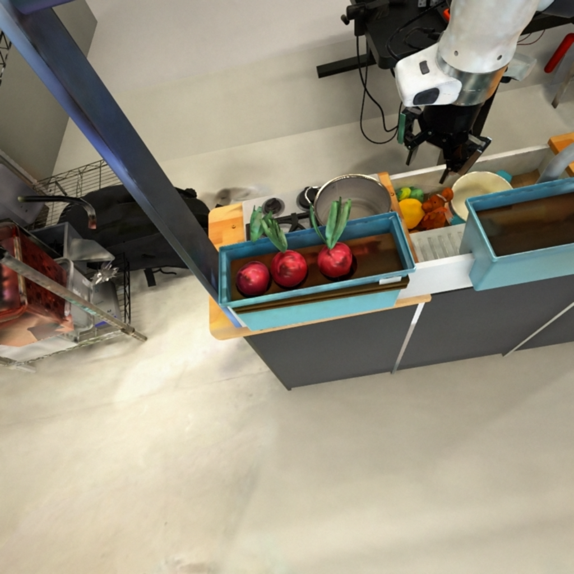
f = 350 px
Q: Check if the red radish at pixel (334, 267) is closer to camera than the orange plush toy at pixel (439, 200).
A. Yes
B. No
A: A
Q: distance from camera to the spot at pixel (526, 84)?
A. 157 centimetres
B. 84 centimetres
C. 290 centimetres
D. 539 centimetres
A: A
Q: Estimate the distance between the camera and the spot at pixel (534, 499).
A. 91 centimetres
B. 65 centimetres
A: A
